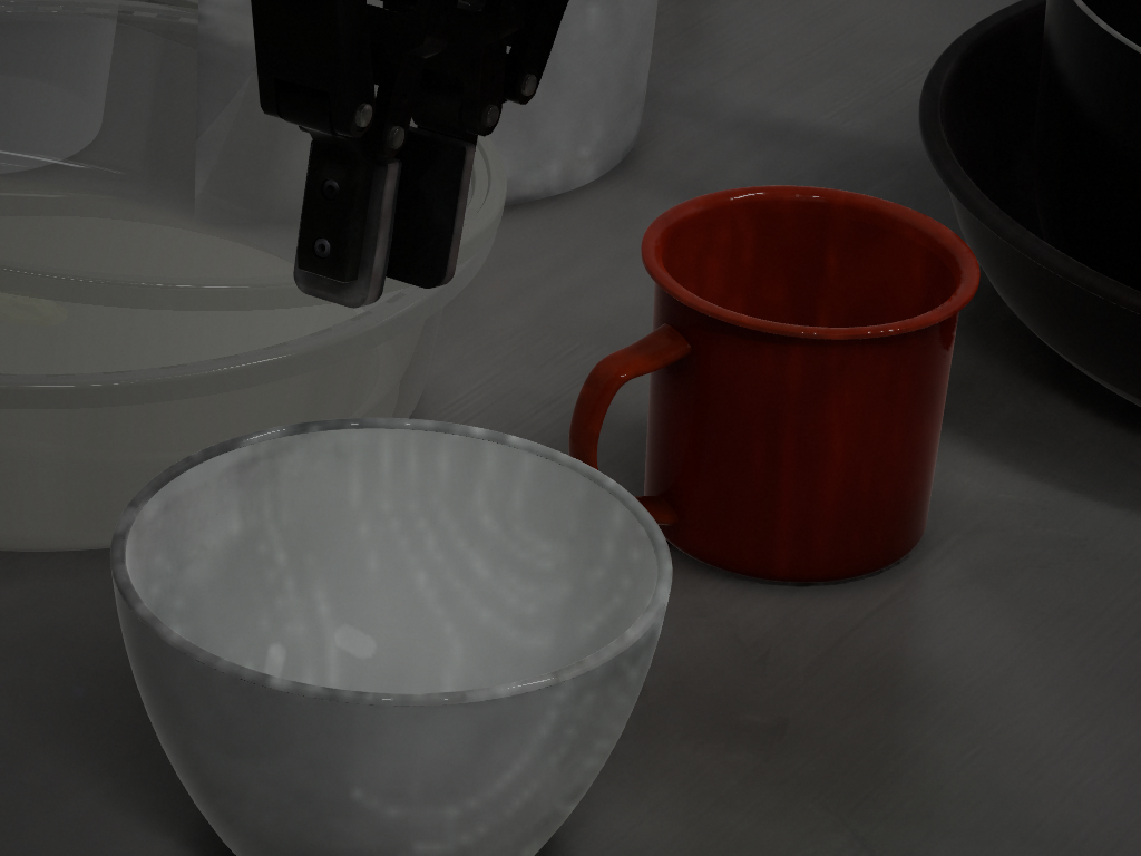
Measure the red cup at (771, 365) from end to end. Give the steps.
Actual span ≈ 11.4 cm
Edges: (727, 571), (811, 186)
Span in pixels = √((811 - 727)² + (571 - 186)²) = 394 px
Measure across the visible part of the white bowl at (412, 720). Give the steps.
Actual span ≈ 12.2 cm
Edges: (122, 636), (659, 636)
Span in pixels = 659 - 122 = 537 px
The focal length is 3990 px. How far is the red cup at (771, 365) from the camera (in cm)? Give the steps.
Depth = focal length × actual span / span in pixels = 3990 × 11.4 / 394 = 115.4 cm
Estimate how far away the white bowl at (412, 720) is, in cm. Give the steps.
Depth = focal length × actual span / span in pixels = 3990 × 12.2 / 537 = 90.6 cm
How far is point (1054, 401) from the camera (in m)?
1.180
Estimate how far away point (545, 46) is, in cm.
98.7
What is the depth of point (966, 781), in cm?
99.6
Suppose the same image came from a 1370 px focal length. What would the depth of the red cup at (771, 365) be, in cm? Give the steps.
Depth = focal length × actual span / span in pixels = 1370 × 11.4 / 394 = 39.6 cm
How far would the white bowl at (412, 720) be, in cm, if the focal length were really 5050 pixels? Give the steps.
Depth = focal length × actual span / span in pixels = 5050 × 12.2 / 537 = 114.7 cm
